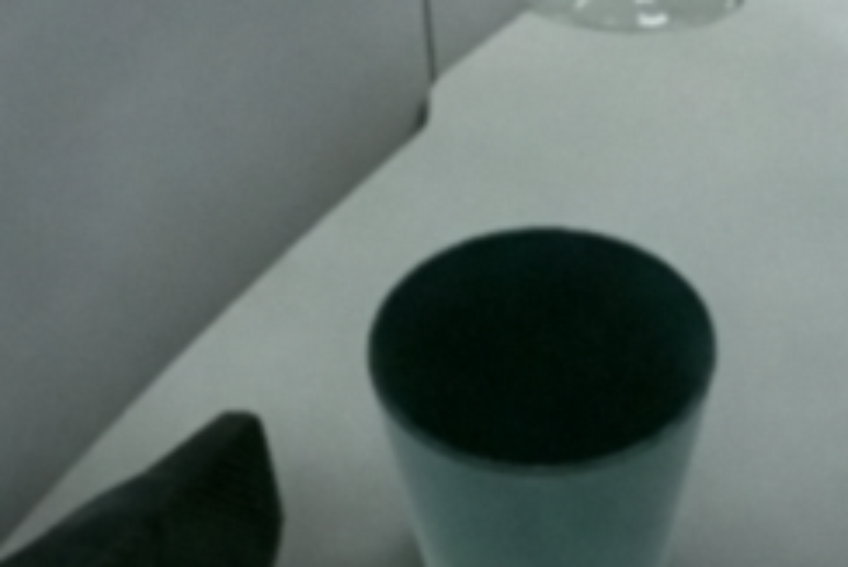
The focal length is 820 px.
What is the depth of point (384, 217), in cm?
37.0
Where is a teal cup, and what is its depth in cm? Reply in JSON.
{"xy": [509, 419], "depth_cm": 23.4}
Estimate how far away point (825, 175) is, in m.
0.39
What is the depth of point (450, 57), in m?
0.48
